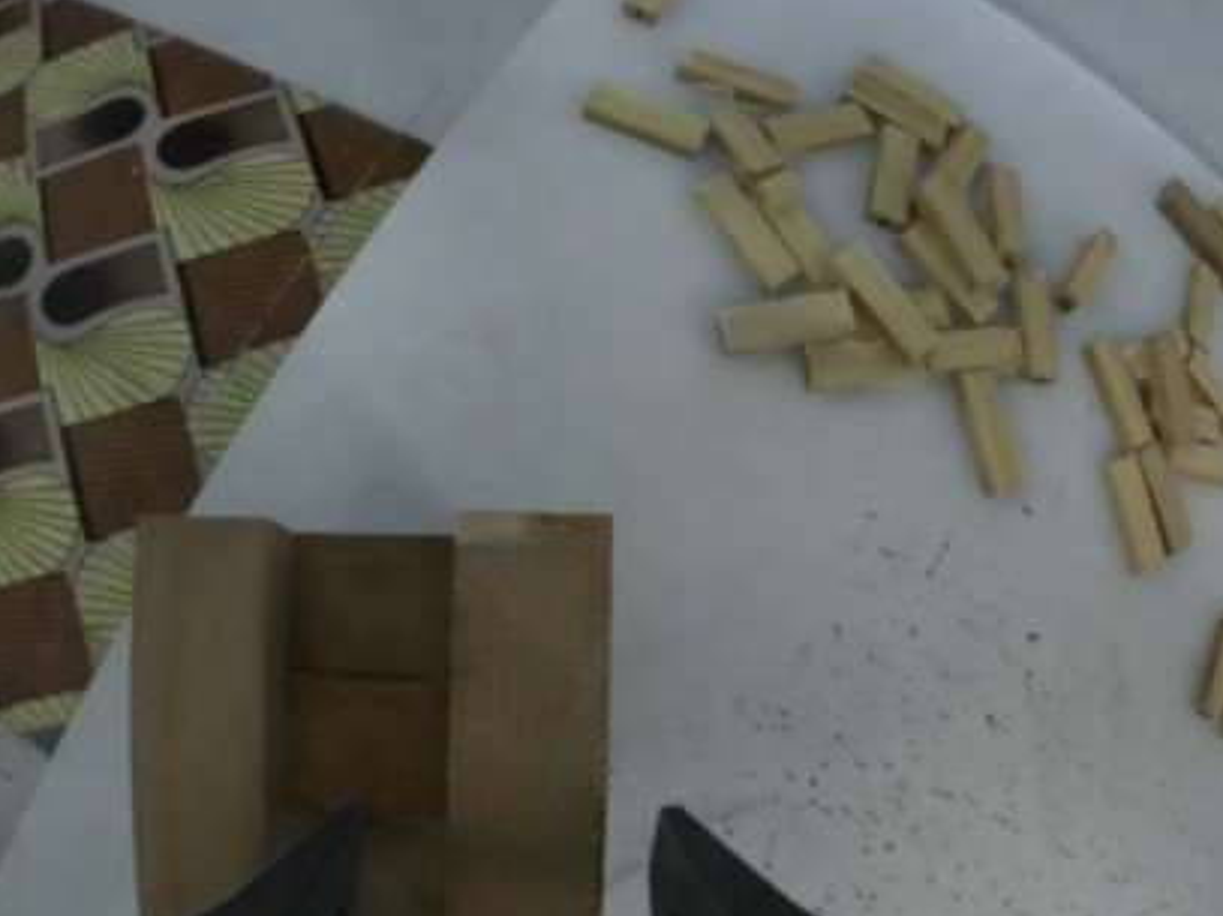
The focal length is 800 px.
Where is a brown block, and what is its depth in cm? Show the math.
Location: (509, 731)
Endpoints: (451, 744), (609, 748)
Span in the image = √((609 − 451)² + (748 − 744)²) = 158 px
True span ≈ 2.2 cm
Depth = focal length × true span / span in the image = 800 × 2.2 / 158 = 11.1 cm
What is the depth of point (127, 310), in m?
0.86
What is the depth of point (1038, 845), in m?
0.25
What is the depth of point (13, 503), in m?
0.81
